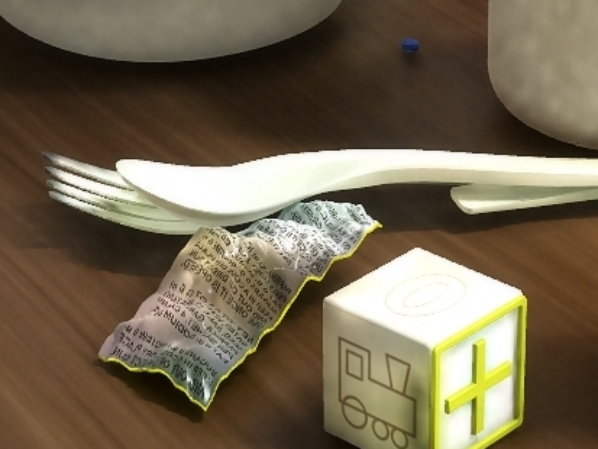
depth from camera for the crumpled wrapper at pixel (204, 293)
Give it in millimetres. Leave out the unit.
551
Looking at this photo, is the plastic utensil at pixel (145, 216) farther from the camera than the spot at pixel (309, 0)? Answer yes or no.
no
Where along the depth axis is the spot at pixel (488, 226), counting from the camera? Give it in millimetres. Leave out the unit.
600
i need the depth for the spot at pixel (94, 96)
Give it in millimetres. Leave out the unit.
672
Estimate depth: the spot at pixel (508, 152). Give it in millimetres. Leave out the unit.
638
Is the spot at pixel (238, 177) less than 920 mm from the camera? Answer yes or no.
yes
How far does the camera sit from the spot at pixel (494, 52)? Give it in millimetres. Leave out the unit.
647
